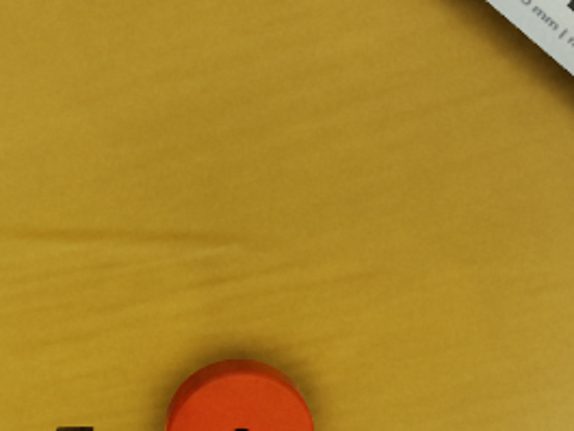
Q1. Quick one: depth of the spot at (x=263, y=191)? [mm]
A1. 214

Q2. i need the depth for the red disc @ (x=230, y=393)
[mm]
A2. 211

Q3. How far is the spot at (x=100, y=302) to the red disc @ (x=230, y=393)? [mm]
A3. 39

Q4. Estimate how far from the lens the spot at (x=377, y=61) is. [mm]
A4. 215

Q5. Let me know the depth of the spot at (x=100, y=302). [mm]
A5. 210

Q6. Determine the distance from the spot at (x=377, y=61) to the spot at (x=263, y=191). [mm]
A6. 39

